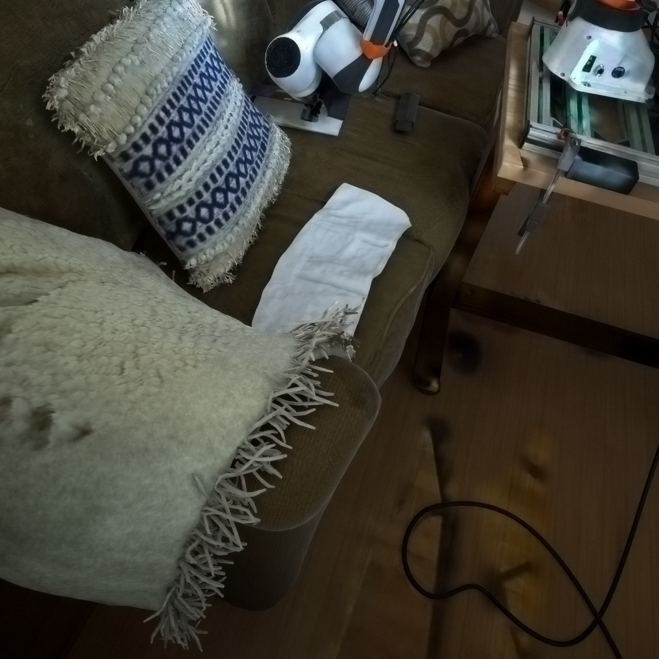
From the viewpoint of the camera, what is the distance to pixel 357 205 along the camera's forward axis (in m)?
1.335

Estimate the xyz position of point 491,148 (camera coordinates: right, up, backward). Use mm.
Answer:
(348, 389, -1372)

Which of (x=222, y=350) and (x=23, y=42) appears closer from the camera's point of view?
(x=222, y=350)

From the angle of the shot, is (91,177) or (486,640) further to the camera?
(486,640)

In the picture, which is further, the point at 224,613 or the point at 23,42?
the point at 224,613

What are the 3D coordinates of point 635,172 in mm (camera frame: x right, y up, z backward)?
(516, 265, -1076)

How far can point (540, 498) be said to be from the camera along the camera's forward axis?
152.2 centimetres

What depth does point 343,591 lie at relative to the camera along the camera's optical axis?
51.20 inches

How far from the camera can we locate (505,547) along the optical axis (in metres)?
1.426

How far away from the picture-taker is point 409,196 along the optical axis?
54.64 inches

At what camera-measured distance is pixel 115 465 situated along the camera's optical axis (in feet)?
1.917

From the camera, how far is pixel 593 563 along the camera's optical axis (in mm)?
1437

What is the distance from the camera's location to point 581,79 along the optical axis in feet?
3.965

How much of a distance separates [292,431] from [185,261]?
53.3 cm

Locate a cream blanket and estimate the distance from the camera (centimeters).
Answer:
(143,387), 64.0 centimeters

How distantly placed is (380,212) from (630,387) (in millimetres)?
973

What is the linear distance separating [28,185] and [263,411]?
0.549m

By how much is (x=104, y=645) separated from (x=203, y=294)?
2.188 ft
